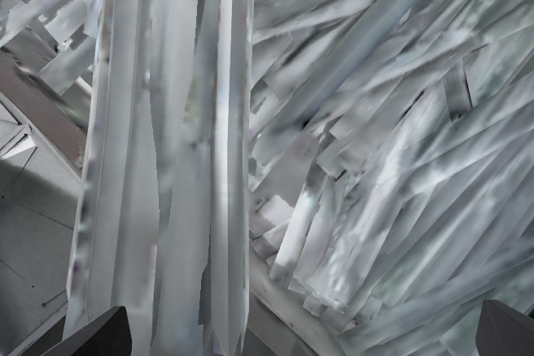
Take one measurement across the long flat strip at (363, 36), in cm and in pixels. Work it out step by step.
Physical size ≈ 2.5 cm
Endpoints: (352, 26), (375, 46)
Size in pixels = sqrt((375 - 352)^2 + (46 - 26)^2) = 30 px
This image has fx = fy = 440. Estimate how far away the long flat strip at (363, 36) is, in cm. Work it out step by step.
Distance = focal length * physical size / size in pixels = 440 * 2.5 / 30 = 36.7 cm
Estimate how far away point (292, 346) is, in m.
0.33
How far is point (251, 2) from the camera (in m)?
0.16
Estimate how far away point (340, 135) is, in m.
0.34
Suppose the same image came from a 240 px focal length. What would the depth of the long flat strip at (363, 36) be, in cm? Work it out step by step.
Distance = focal length * physical size / size in pixels = 240 * 2.5 / 30 = 20.0 cm
